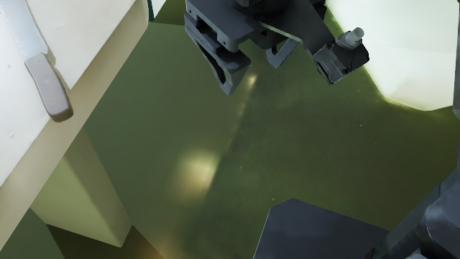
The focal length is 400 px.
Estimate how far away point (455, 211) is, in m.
0.164
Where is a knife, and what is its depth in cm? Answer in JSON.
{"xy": [51, 99], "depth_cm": 49.1}
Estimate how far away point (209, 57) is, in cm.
35.9
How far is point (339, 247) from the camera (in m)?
1.266
